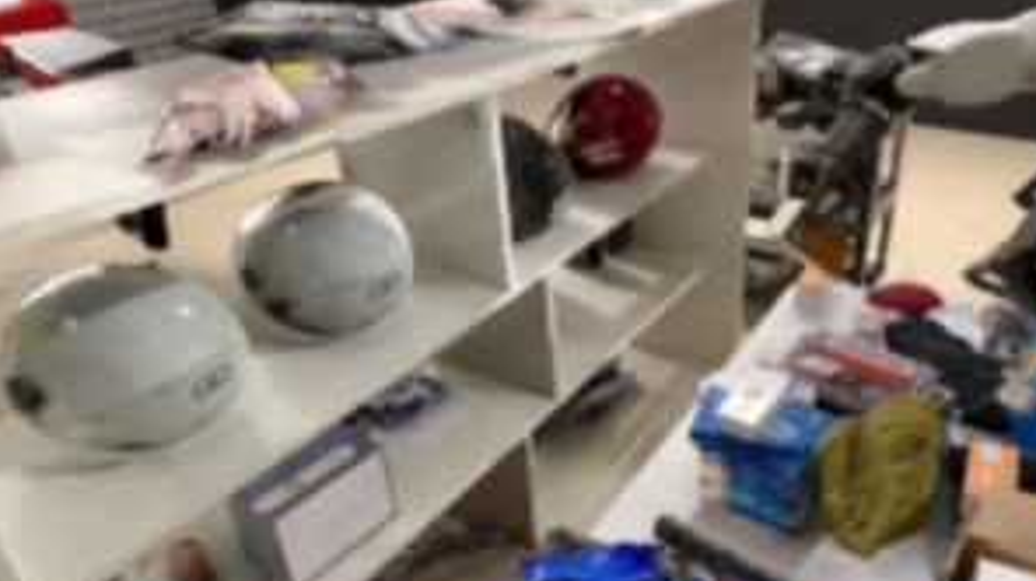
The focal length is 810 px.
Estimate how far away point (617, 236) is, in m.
2.264
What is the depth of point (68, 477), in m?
1.046
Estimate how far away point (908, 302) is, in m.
1.237
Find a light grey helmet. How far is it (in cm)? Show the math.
Location: (330, 288)
Opposite edges: (231, 259), (412, 259)
Apparent size = 412 - 231 = 181 px
True size ~ 27.5 cm
Distance from the camera = focal length * true size / apparent size = 810 * 27.5 / 181 = 123.1 cm
